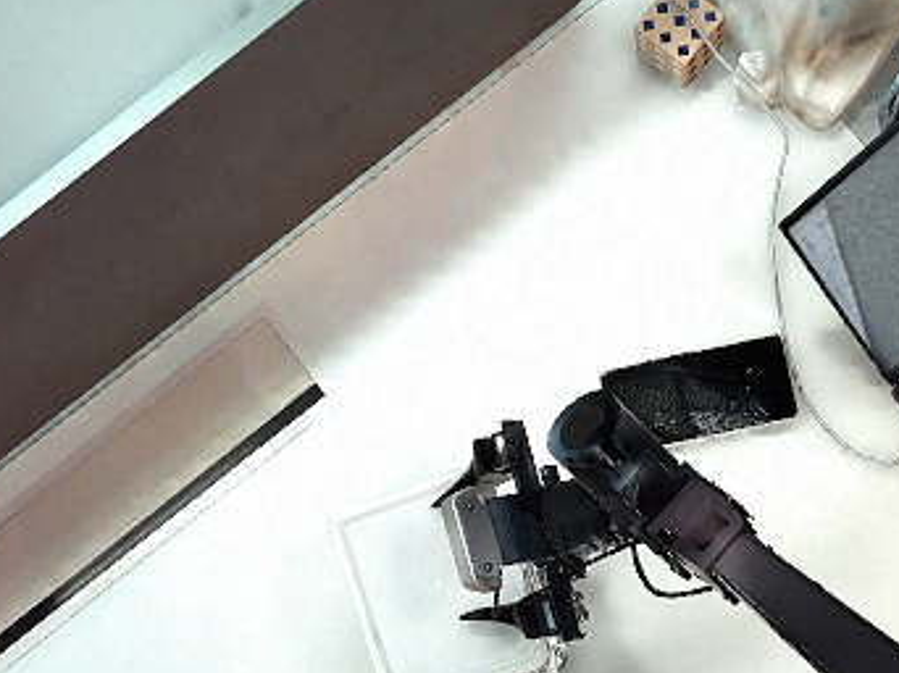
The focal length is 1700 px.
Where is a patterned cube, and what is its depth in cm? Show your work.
Position in the image: (684, 53)
Opposite edges: (642, 16), (699, 72)
Size in pixels = √((699 - 642)² + (72 - 16)²) = 80 px
Real size ≈ 7.2 cm
Distance from the camera = focal length · real size / size in pixels = 1700 · 7.2 / 80 = 153.0 cm
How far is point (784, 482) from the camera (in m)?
1.479
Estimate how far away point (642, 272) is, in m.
1.513
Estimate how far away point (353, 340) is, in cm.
152.3
